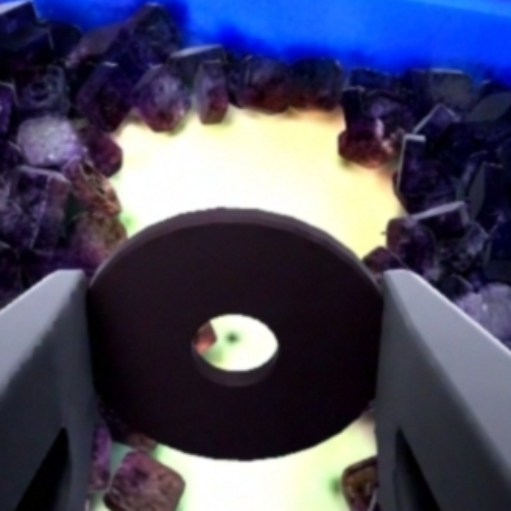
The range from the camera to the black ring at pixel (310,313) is 9.3 centimetres.
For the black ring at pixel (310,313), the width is 2.7 centimetres.
